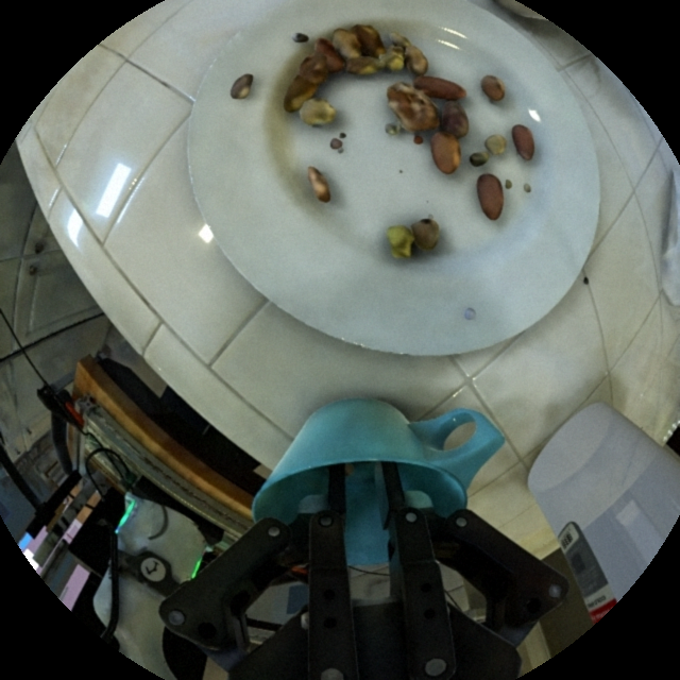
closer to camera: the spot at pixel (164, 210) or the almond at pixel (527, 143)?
The almond at pixel (527, 143).
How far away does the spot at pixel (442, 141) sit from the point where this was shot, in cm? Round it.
Roughly 9 centimetres.
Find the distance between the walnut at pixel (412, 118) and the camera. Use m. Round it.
Roughly 0.08 metres.
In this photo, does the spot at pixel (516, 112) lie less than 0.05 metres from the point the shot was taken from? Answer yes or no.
No.
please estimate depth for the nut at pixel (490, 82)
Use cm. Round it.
Roughly 7 centimetres.
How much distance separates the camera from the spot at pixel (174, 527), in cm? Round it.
Roughly 28 centimetres.
